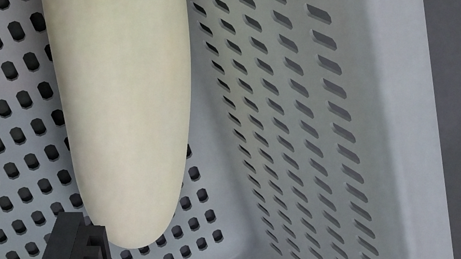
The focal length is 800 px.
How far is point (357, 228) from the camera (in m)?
0.240
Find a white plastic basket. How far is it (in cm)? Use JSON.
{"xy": [392, 167], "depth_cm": 20.1}
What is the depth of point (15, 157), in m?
0.271
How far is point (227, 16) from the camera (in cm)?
23.6
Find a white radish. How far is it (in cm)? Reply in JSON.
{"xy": [109, 20], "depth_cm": 21.8}
